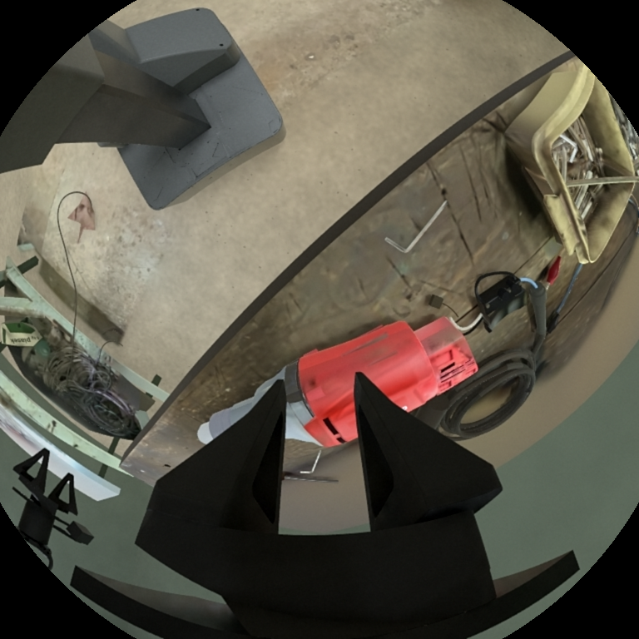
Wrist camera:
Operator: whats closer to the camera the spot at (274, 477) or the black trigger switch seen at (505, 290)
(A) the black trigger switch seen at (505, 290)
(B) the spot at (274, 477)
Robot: (B)
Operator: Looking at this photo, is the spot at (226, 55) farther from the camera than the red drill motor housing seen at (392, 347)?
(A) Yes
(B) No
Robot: (A)
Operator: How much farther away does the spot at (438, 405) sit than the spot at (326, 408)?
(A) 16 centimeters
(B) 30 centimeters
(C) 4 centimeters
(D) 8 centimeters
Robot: (D)
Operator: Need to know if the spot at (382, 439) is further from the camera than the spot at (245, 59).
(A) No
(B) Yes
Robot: (A)
